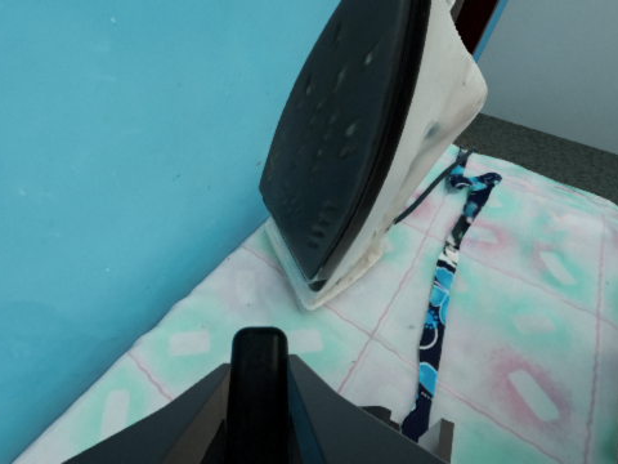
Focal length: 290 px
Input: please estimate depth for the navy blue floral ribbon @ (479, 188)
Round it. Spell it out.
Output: seventeen inches
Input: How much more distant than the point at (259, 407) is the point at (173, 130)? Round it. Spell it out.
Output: six inches
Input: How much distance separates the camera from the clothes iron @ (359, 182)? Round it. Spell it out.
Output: seven inches
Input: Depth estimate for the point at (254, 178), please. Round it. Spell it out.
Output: fourteen inches
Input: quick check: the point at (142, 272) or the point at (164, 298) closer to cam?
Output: the point at (142, 272)
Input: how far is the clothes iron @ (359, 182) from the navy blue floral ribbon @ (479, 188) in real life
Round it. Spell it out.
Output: twelve inches
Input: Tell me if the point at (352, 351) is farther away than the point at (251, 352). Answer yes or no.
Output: yes
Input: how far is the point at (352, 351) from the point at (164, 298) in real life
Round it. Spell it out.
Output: eight inches
